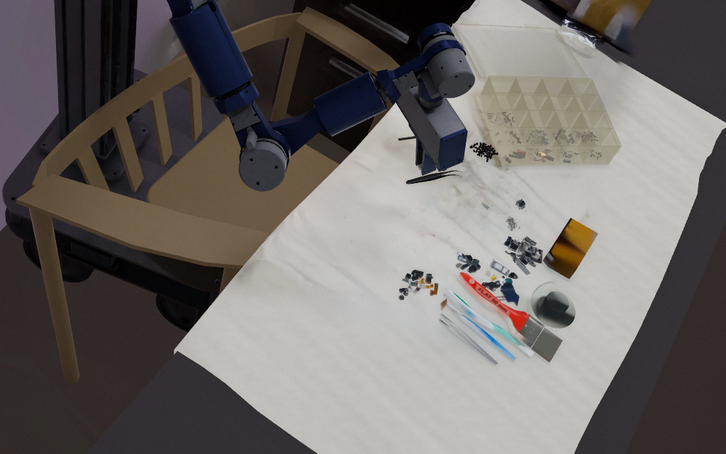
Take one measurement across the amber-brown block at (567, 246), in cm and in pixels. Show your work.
True size ~ 5.8 cm
Edge pixels: (556, 239), (584, 257)
Size in the image = sqrt((584 - 556)**2 + (257 - 239)**2) = 33 px
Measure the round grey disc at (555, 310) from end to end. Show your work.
True size ~ 8.1 cm
Edge pixels: (536, 290), (569, 324)
Size in the image = sqrt((569 - 536)**2 + (324 - 290)**2) = 47 px
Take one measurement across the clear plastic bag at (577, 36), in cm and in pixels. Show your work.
True size ~ 8.6 cm
Edge pixels: (561, 27), (595, 47)
Size in the image = sqrt((595 - 561)**2 + (47 - 27)**2) = 39 px
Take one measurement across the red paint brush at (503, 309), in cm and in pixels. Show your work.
True size ~ 20.6 cm
Edge pixels: (459, 273), (555, 351)
Size in the image = sqrt((555 - 459)**2 + (351 - 273)**2) = 124 px
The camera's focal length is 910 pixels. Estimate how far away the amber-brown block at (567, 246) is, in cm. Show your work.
Depth = focal length * true size / size in the image = 910 * 5.8 / 33 = 159.9 cm
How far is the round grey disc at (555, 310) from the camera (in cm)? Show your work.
Depth = focal length * true size / size in the image = 910 * 8.1 / 47 = 156.8 cm
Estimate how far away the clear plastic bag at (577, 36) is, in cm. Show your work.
Depth = focal length * true size / size in the image = 910 * 8.6 / 39 = 200.7 cm
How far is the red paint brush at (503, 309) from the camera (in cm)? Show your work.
Depth = focal length * true size / size in the image = 910 * 20.6 / 124 = 151.2 cm
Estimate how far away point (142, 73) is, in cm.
227.3
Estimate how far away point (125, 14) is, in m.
1.858
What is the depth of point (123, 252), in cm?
196.2
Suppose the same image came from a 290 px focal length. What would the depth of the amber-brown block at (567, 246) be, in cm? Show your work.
Depth = focal length * true size / size in the image = 290 * 5.8 / 33 = 51.0 cm
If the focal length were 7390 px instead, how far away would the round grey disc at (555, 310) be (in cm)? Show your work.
Depth = focal length * true size / size in the image = 7390 * 8.1 / 47 = 1273.6 cm
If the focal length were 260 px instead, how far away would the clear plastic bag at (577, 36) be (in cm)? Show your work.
Depth = focal length * true size / size in the image = 260 * 8.6 / 39 = 57.3 cm
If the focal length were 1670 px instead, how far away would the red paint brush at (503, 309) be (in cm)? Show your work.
Depth = focal length * true size / size in the image = 1670 * 20.6 / 124 = 277.4 cm
